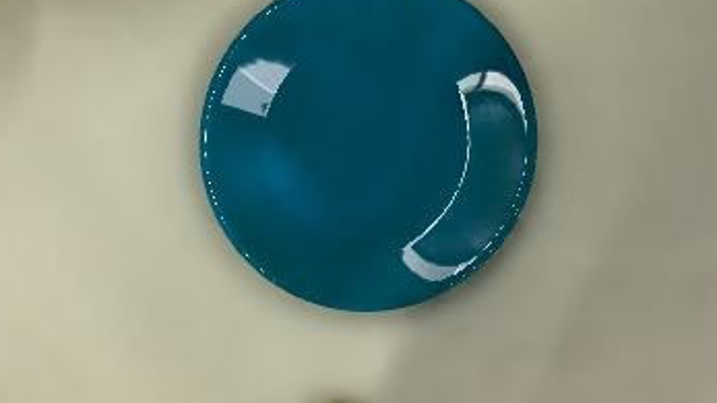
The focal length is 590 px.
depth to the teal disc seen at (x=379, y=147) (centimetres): 18.3
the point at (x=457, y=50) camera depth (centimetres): 17.6
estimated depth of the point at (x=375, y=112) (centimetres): 18.1
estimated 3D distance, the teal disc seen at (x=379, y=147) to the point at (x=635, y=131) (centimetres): 8.0
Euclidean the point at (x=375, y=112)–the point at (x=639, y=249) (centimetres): 9.6
